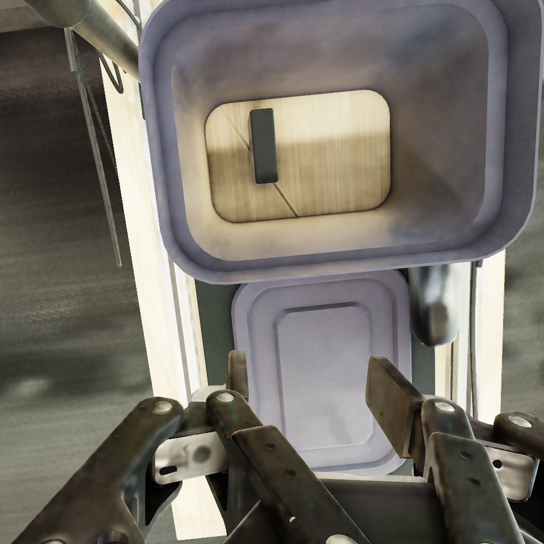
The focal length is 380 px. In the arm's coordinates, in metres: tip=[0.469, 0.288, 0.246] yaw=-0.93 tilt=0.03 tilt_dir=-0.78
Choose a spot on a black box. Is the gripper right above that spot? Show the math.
Black box: at (266, 130)
Going straight down, the gripper lands at: (255, 261)
Gap right in the picture ≈ 0.014 m
Gap up in the picture ≈ 0.161 m
Picture right, in the arm's axes = (cos(yaw), sin(yaw)) = (cos(-0.93), sin(-0.93)) = (0.598, -0.802)
Picture up, in the arm's axes = (-sin(yaw), cos(yaw)) = (0.802, 0.598)
Move = gap right × picture right + gap up × picture up = 0.014 × (0.598, -0.802) + 0.161 × (0.802, 0.598) = (0.137, 0.085) m
New position = tip + move = (0.469, 0.288) + (0.137, 0.085) = (0.606, 0.373) m
Distance to move = √(0.137² + 0.085²) = 0.161 m
Lined up (within 0.02 m)? 0.161 ≥ 0.02, so no
